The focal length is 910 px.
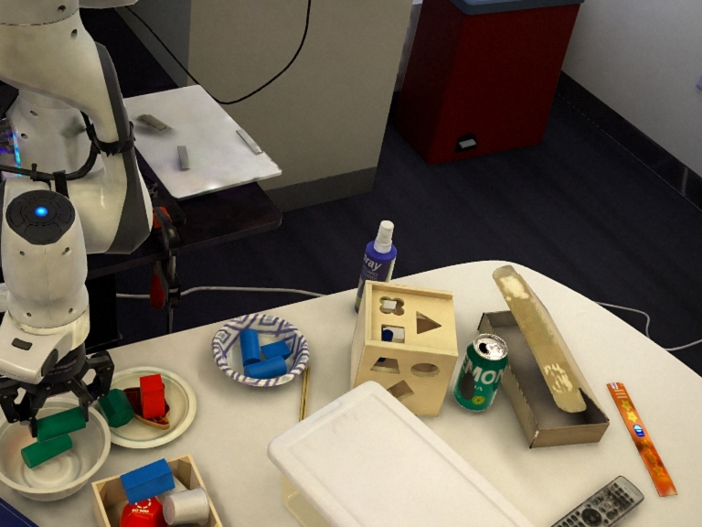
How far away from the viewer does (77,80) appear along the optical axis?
938mm

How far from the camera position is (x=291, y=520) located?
1.243 meters

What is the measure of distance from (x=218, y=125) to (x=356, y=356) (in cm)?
52.5

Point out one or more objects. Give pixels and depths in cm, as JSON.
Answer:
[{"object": "green cylinder", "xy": [56, 422], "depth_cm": 117.4}, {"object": "green soda can", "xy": [486, 356], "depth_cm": 136.7}, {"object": "white rectangular panel", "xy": [197, 130], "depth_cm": 162.7}, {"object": "cardboard box", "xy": [533, 340], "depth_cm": 140.1}]

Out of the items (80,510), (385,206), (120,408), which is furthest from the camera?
(385,206)

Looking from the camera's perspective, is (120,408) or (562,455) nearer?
(120,408)

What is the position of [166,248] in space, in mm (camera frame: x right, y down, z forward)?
(-281, -23, 1398)

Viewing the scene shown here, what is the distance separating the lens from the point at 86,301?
3.415 feet

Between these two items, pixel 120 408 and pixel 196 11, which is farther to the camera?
pixel 196 11

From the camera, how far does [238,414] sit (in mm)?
1366

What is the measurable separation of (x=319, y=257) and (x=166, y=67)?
2.366 ft

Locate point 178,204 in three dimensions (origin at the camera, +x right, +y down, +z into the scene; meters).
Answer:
(-0.278, -0.095, 1.480)

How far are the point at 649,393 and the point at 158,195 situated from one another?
2.882 ft

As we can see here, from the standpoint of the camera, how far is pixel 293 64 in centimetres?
259.3

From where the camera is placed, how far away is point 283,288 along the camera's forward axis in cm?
268.5

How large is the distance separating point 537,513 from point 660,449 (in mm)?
264

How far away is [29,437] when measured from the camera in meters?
1.262

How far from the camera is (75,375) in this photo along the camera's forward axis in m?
1.128
